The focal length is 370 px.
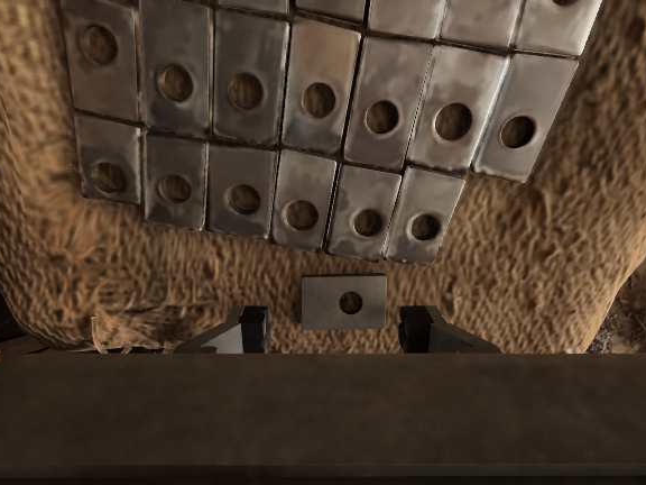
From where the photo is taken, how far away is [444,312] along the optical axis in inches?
6.68

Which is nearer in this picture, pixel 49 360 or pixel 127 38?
pixel 49 360

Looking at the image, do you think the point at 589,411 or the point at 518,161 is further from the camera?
the point at 518,161

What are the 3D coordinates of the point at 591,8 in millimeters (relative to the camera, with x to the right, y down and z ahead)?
(87, -76, 119)

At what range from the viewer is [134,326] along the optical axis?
0.172 metres

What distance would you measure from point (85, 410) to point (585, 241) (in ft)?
0.591

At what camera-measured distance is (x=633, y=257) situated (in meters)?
0.157

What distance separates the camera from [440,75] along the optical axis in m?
0.128

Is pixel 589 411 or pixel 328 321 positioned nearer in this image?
pixel 589 411

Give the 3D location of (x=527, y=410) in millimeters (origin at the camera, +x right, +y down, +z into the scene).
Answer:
(47, 38, 83)

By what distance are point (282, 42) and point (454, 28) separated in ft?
0.189

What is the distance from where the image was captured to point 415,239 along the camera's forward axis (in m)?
0.156

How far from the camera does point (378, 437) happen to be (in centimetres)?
7.7

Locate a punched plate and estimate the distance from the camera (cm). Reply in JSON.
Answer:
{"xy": [326, 47], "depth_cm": 12.4}

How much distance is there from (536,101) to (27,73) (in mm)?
177

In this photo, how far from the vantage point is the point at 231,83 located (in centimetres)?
13.2

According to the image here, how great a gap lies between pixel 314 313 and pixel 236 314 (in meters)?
0.036

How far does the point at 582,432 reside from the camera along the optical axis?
3.05 inches

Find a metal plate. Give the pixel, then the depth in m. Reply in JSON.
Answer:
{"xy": [328, 290], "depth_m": 0.163}
